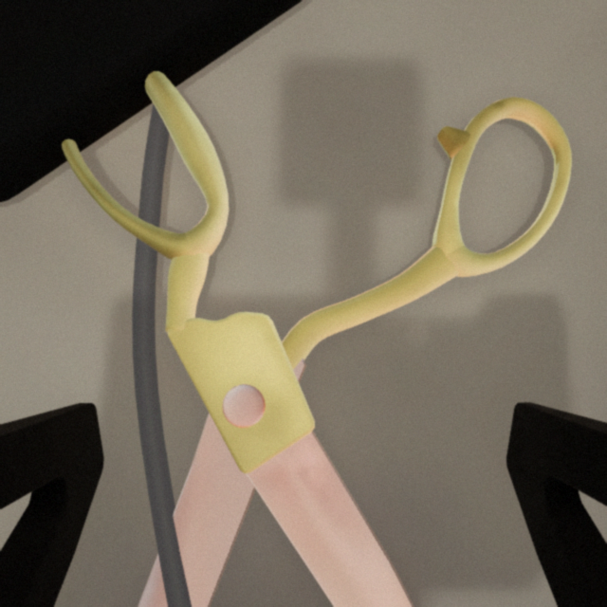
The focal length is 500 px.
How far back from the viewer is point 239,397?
12.8 centimetres

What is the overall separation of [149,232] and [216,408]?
5.1 cm

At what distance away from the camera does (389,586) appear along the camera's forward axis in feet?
0.403

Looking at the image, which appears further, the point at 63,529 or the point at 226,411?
the point at 226,411

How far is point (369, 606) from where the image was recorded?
0.122m

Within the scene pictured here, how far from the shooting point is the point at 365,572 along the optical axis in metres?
0.124

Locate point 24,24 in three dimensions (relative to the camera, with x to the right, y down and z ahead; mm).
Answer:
(-74, -74, 133)

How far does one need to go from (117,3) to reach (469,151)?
0.106 meters

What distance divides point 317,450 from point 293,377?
0.020 meters

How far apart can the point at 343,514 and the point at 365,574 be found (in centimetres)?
1.5

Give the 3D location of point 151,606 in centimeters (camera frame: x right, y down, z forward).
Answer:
(-3.8, 7.5, 12.4)

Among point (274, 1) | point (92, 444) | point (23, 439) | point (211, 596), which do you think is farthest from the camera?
point (274, 1)

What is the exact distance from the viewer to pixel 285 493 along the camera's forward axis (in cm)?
12.7

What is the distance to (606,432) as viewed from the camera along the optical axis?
68 mm

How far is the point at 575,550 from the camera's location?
3.02 inches

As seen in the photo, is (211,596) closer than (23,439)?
No

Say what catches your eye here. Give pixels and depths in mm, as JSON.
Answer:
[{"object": "yellow handled scissors", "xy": [242, 357], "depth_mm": 131}]

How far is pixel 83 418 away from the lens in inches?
3.51
